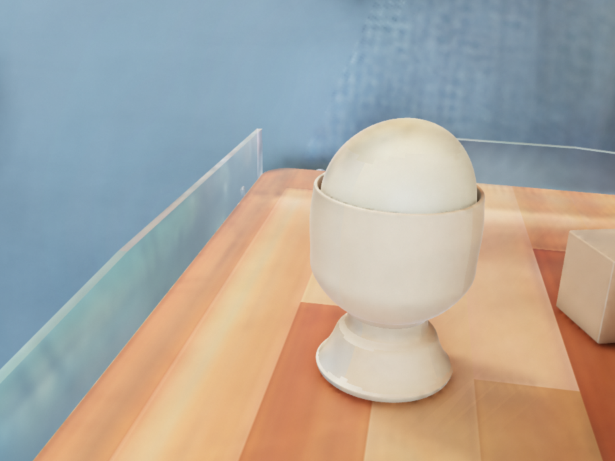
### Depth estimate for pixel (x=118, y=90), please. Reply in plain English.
Estimated at 50.0cm.

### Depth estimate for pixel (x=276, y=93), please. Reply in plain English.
Estimated at 48.3cm.

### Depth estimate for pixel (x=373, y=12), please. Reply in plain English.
Estimated at 46.1cm.

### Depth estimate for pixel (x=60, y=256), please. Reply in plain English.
Estimated at 53.9cm.

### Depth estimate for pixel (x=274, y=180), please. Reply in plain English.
Estimated at 40.2cm.

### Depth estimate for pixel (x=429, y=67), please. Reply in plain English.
Estimated at 46.4cm.

